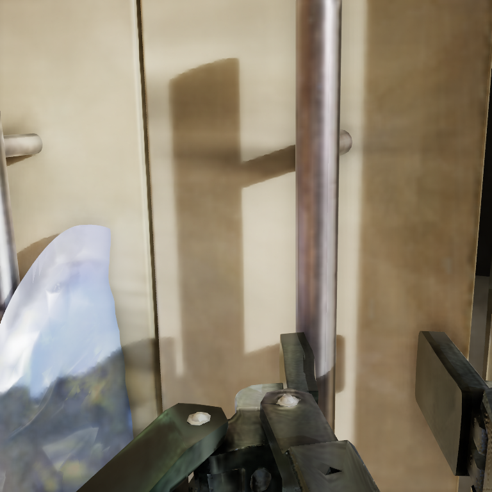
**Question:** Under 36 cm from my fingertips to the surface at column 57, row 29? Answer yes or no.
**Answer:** yes

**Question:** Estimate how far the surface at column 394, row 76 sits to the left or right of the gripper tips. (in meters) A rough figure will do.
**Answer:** 0.01 to the right

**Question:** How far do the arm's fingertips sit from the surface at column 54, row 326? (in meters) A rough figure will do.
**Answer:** 0.11

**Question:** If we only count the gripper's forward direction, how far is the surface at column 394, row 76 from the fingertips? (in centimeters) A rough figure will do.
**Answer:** 2

